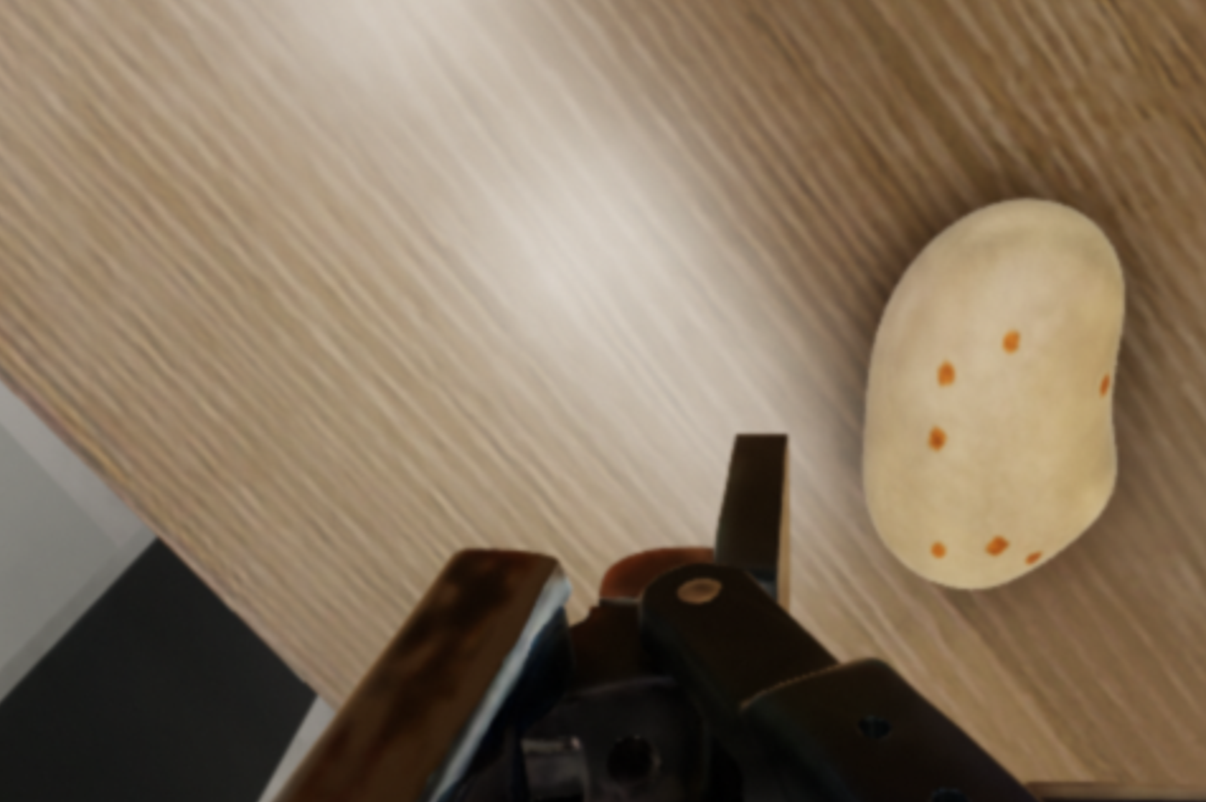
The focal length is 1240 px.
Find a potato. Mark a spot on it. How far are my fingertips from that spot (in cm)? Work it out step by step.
Where the fingertips would meet: pixel (1042, 469), depth ≈ 16.7 cm
Potato: pixel (1004, 445), depth ≈ 17.9 cm
Forward = object depth - fingertip depth = 17.9 - 16.7 = 1.2 cm
Right of the fingertips ≈ -0.2 cm
Down from the fingertips ≈ -0.2 cm
Total distance = √(forward² + right² + down²) = √(1.2² + (-0.2)² + (-0.2)²) = 1.2 cm
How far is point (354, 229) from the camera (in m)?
0.205
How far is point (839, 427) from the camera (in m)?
0.212
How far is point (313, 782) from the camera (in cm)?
8.5
